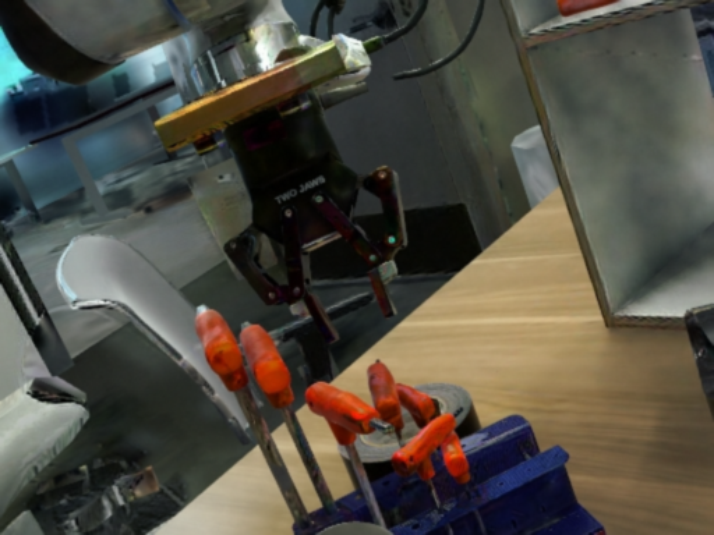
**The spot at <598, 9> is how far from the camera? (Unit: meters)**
0.872 metres

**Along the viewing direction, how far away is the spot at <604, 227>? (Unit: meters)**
0.980 metres

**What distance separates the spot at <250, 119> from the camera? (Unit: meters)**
0.689 metres

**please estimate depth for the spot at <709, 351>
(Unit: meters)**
0.807 metres

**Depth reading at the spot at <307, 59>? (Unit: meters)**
0.617 metres

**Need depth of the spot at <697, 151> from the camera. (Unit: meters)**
1.097 metres

